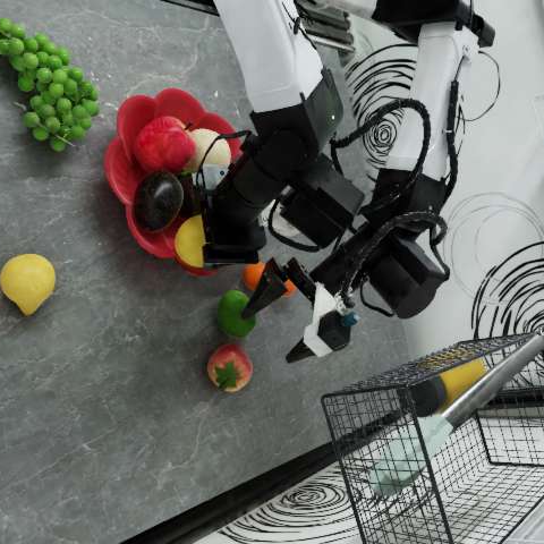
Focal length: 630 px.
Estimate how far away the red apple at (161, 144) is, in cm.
79.0
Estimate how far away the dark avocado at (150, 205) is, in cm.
79.0
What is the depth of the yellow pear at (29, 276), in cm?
64.2
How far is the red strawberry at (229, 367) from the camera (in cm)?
82.6
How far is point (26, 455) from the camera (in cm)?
65.5
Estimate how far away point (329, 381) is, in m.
1.020
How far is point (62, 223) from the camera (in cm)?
74.2
